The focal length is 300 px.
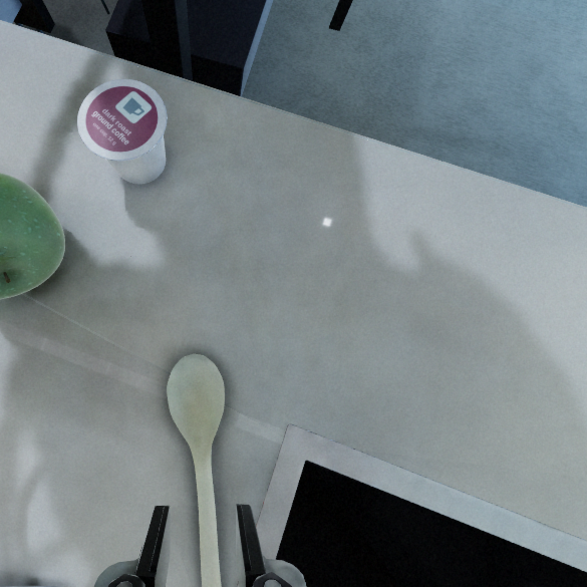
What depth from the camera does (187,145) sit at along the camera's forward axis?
0.194 meters

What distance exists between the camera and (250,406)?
19.2 cm

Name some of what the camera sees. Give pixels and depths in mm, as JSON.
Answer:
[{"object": "pale spoon", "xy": [195, 415], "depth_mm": 178}, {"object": "coffee pod", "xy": [140, 116], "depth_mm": 143}]

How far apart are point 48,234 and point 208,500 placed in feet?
0.563

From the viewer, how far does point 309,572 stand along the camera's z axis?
45.2 cm

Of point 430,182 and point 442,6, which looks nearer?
point 430,182

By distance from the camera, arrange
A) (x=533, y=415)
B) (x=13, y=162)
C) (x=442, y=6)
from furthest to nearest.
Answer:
(x=442, y=6) → (x=533, y=415) → (x=13, y=162)

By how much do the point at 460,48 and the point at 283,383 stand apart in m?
1.696

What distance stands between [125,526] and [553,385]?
27.6cm

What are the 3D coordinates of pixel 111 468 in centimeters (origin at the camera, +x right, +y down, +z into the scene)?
(-11.4, 10.5, 16.4)

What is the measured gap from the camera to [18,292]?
135mm

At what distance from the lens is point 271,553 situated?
0.613ft

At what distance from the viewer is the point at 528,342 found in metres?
0.249

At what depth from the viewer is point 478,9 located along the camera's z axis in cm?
143.7

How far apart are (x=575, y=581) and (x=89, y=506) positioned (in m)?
0.378

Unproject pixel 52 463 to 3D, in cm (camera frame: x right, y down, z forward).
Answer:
(-14.9, 10.3, 15.3)

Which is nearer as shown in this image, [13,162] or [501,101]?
[13,162]

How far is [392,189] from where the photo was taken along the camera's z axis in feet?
0.770
